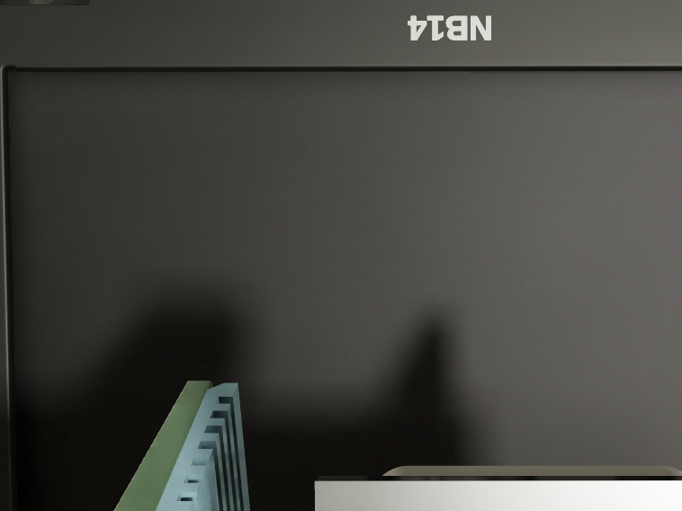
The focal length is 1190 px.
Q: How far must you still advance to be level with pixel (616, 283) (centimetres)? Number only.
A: 21.5
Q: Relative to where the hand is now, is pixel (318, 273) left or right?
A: left
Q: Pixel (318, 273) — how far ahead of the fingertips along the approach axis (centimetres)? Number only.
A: 21.6
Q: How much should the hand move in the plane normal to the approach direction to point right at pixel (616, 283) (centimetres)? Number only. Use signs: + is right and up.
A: +4.3, -6.5
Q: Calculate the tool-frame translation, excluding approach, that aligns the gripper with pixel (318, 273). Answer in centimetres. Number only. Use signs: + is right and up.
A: -5.6, -6.2
